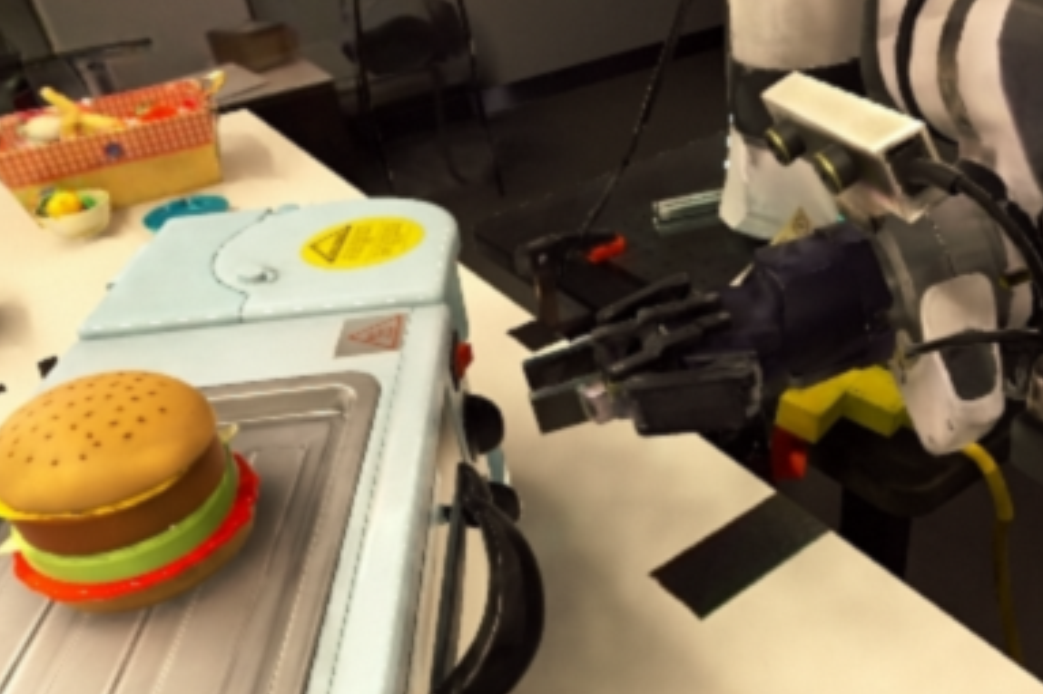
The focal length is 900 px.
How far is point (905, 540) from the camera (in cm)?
119.7
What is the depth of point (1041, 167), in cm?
39.7
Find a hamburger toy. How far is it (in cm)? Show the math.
Position in the image: (118, 480)
Edges: (101, 373), (143, 609)
Size in the image = sqrt((143 - 101)^2 + (609 - 373)^2) = 240 px
Physical size: about 7.7 cm
Distance = focal length * physical size / size in the image = 900 * 7.7 / 240 = 28.9 cm
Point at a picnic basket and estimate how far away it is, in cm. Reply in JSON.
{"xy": [172, 151], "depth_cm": 113.1}
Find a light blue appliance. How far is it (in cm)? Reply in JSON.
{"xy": [355, 303], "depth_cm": 42.9}
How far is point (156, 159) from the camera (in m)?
1.13
